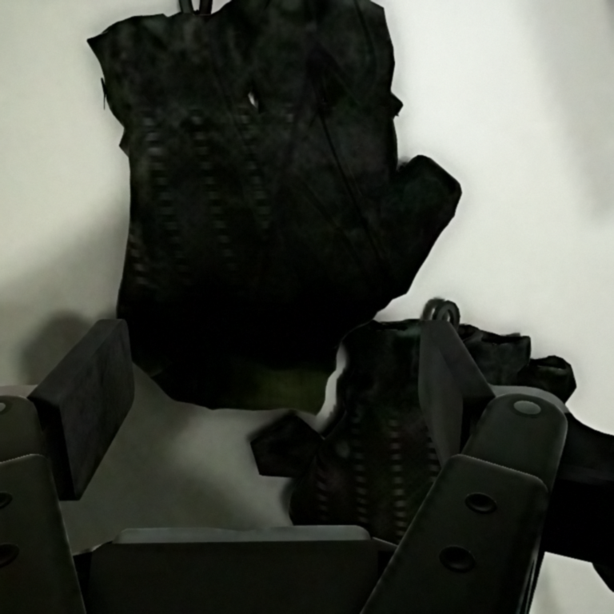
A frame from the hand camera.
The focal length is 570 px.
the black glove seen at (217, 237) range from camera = 8 in
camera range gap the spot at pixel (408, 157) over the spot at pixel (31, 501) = 7 in
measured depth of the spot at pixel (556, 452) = 3 in
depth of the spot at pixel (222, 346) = 9 in
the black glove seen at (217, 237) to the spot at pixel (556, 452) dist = 6 in
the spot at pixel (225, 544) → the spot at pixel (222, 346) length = 6 in
